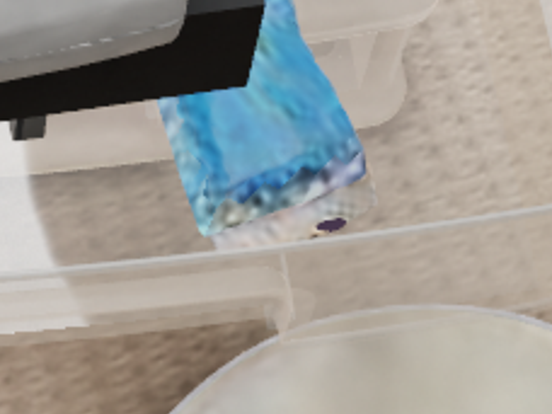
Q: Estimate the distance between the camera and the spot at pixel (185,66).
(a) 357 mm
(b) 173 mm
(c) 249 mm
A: (a)
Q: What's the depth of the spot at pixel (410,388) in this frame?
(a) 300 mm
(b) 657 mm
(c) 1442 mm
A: (b)
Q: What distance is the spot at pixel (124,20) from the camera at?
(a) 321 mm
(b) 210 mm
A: (a)
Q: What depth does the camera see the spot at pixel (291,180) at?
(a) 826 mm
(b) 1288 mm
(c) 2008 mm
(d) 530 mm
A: (d)
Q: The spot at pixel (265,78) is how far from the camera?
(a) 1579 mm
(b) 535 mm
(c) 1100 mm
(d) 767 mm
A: (b)
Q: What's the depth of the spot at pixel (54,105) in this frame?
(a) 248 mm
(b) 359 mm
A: (b)
